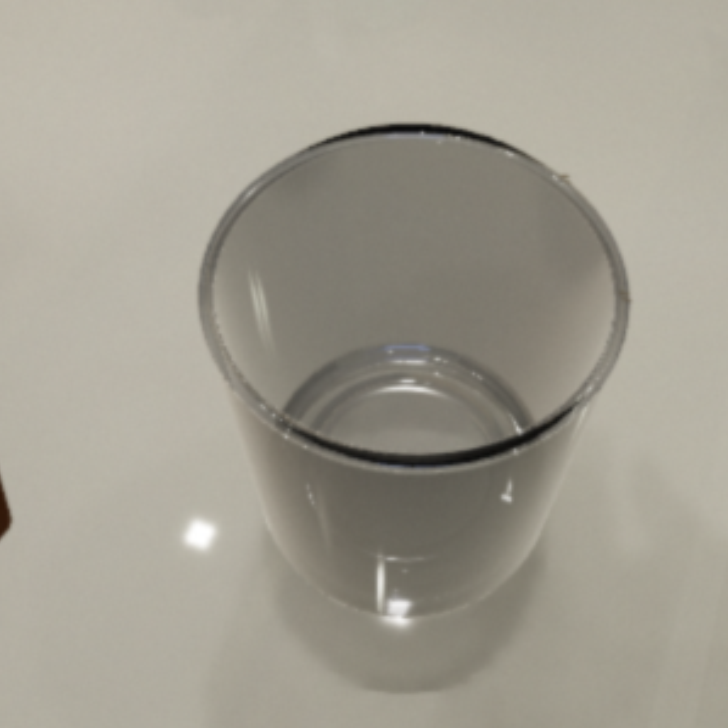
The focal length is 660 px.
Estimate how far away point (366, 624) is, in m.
0.17
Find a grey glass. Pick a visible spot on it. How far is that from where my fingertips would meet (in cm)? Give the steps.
Where the fingertips would meet: at (383, 475), depth ≈ 6.5 cm
Grey glass: at (395, 478), depth ≈ 9.4 cm
Ahead = object depth - fingertip depth = 9.4 - 6.5 = 2.9 cm
Right of the fingertips ≈ 0.1 cm
Down from the fingertips ≈ 0.5 cm
Straight-line distance = sqrt(ahead^2 + right^2 + down^2) = sqrt(2.9^2 + 0.1^2 + 0.5^2) = 2.9 cm
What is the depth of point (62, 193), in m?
0.24
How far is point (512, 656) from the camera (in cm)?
16.3
